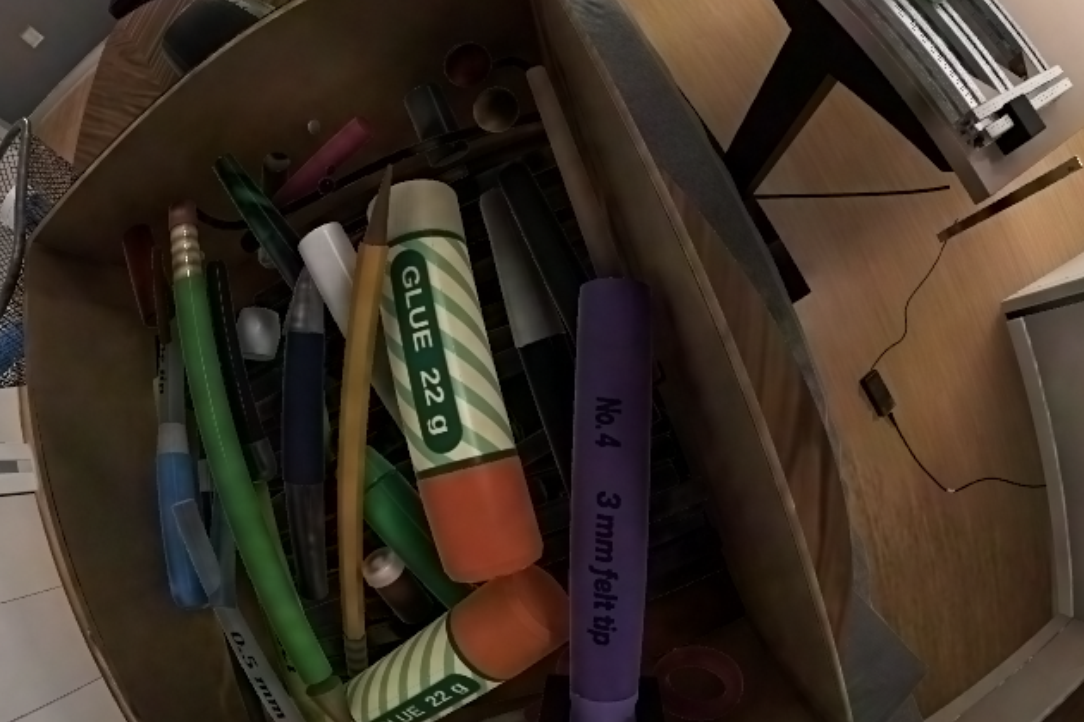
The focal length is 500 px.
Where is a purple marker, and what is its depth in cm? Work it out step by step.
Location: (616, 520)
Edge pixels: (569, 529), (648, 532)
Span in pixels = √((648 - 569)² + (532 - 529)²) = 79 px
Physical span ≈ 1.8 cm
Depth = focal length × physical span / span in pixels = 500 × 1.8 / 79 = 11.4 cm
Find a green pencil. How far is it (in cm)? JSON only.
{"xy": [212, 430], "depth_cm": 11.4}
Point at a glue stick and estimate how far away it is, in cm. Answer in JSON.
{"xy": [431, 293], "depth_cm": 11.5}
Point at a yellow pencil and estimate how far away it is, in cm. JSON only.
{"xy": [350, 437], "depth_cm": 11.5}
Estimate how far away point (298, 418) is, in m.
0.12
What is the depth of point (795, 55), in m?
0.58
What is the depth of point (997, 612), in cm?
108.7
